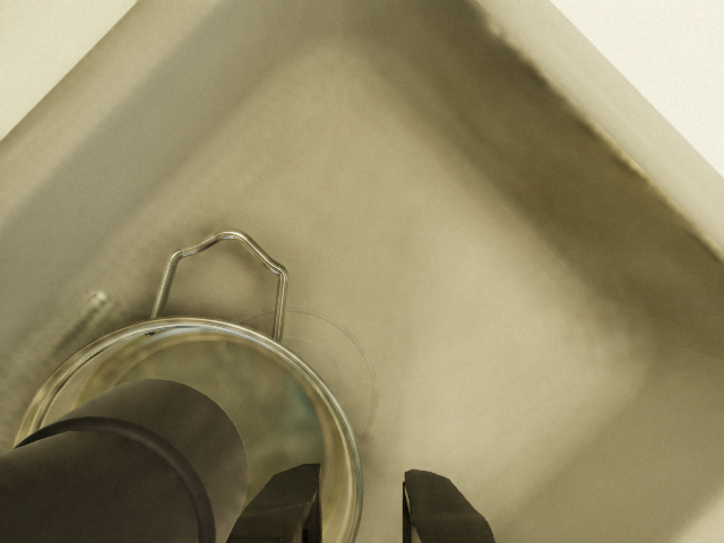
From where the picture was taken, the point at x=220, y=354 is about twenty-one centimetres away.
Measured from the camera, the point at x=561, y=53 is fourteen centimetres away.
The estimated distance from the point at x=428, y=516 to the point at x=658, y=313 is ten centimetres.
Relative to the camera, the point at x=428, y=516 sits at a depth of fourteen centimetres.
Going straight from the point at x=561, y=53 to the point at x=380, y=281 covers ten centimetres.
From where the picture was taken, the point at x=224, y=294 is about twenty-one centimetres away.
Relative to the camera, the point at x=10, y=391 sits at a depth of twenty-one centimetres.
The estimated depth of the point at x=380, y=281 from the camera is twenty-one centimetres.
